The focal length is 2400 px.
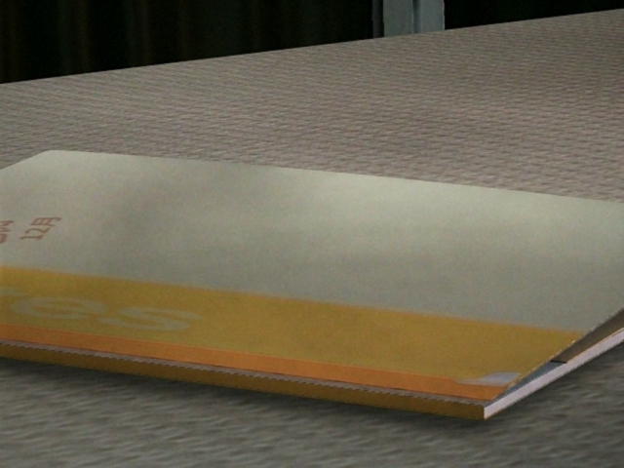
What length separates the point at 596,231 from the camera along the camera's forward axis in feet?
1.93

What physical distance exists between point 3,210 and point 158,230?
0.05 m

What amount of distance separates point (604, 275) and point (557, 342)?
0.05 m

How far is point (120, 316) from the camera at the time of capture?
0.54 meters

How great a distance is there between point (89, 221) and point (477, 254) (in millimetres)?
108

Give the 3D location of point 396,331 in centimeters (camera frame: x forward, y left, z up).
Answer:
(51.8, -1.8, -2.1)

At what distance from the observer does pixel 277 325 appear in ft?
1.73

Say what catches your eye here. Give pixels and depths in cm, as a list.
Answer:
- notebook [328, 270]: 56.6 cm

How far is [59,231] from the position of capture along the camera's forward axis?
61.1cm

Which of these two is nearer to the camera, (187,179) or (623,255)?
(623,255)

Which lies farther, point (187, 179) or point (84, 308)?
point (187, 179)

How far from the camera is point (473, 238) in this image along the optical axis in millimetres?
586

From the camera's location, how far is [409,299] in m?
0.54

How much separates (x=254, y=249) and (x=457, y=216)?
5.4 cm

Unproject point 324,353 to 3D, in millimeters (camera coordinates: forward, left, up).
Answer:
(505, -3, -25)

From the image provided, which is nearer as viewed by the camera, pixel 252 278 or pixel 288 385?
pixel 288 385

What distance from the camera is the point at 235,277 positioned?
0.56 metres

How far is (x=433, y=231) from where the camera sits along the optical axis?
59.3cm
